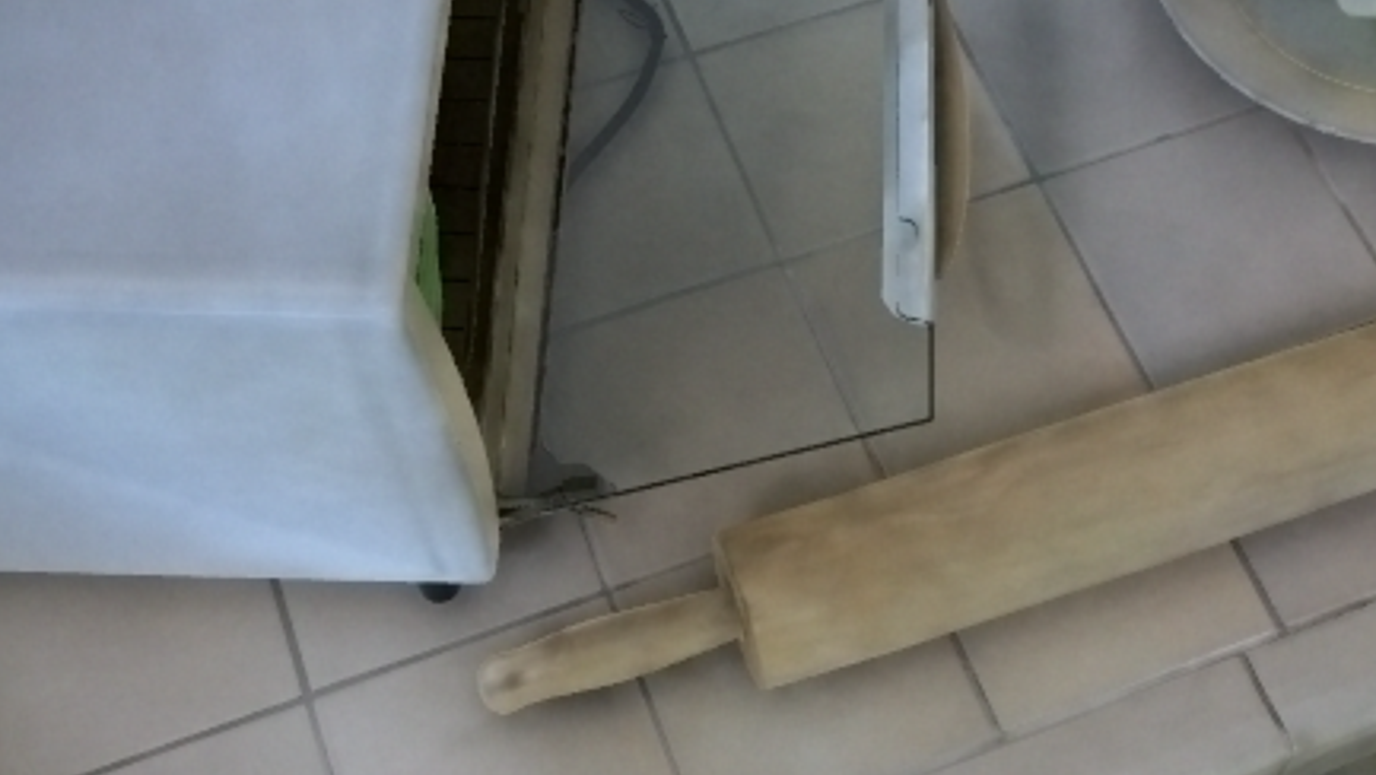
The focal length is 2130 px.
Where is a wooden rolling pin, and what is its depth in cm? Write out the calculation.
Position in the image: (799, 560)
Opposite edges: (1038, 429), (1088, 587)
Apparent size = √((1088 − 1038)² + (587 − 429)²) = 166 px
True size ≈ 5.9 cm
Distance from the camera = focal length × true size / apparent size = 2130 × 5.9 / 166 = 75.7 cm
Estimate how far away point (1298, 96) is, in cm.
86.8
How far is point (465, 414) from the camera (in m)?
0.670
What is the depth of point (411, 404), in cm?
63.3
